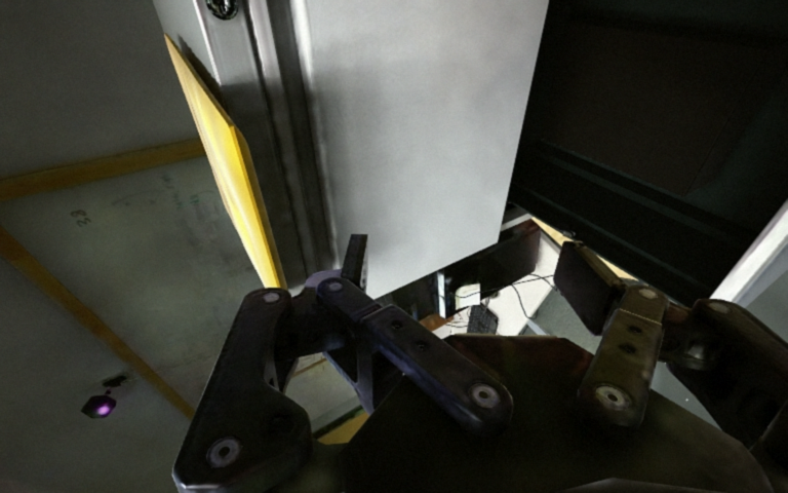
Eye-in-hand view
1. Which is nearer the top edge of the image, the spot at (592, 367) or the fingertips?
the fingertips
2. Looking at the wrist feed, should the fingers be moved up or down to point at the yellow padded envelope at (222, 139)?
up
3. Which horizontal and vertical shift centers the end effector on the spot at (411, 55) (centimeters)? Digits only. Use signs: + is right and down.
(-1.4, -8.1)
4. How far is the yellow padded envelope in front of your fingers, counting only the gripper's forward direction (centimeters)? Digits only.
7.2
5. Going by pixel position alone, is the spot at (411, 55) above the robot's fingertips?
yes
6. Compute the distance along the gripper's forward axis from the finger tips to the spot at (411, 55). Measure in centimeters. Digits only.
20.8
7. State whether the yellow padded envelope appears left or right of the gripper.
left
